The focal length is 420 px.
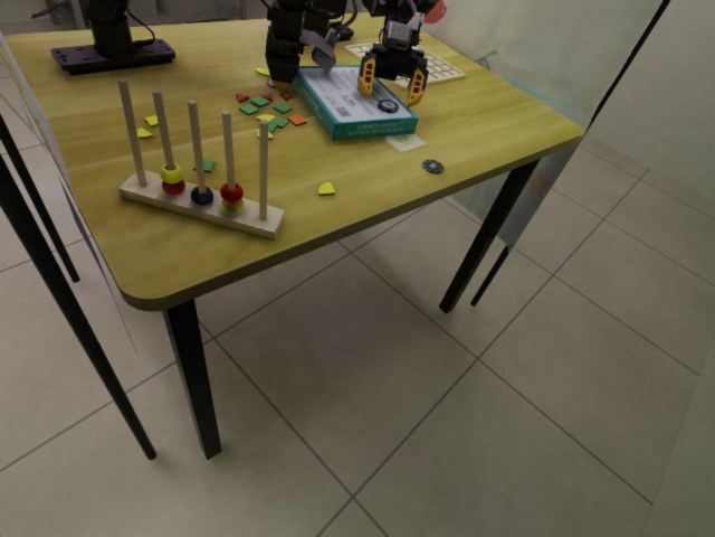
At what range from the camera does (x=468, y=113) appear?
915mm

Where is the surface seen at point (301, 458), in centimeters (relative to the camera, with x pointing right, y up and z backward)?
(-14.6, -49.1, -108.6)

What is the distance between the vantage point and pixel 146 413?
3.584 feet

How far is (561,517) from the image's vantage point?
1.10 m

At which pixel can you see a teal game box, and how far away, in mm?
(409, 128), 790 mm

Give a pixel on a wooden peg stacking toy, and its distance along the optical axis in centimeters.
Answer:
[139, 189], 55.3 centimeters

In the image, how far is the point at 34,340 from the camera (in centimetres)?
116.7

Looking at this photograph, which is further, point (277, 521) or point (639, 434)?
point (639, 434)

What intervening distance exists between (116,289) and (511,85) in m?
1.29

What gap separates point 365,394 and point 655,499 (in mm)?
859

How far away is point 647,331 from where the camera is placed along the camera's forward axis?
1.61 m

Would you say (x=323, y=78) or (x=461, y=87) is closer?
(x=323, y=78)

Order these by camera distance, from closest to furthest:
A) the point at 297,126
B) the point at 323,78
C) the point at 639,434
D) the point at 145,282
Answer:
the point at 145,282 → the point at 297,126 → the point at 323,78 → the point at 639,434

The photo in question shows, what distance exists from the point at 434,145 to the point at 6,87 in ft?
7.14

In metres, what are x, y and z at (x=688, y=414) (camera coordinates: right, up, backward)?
(1.082, -0.476, -1.368)

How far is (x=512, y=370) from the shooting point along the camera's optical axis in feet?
4.53

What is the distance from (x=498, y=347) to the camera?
1436 millimetres

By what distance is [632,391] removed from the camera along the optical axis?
141.4 cm

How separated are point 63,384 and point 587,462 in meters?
1.47
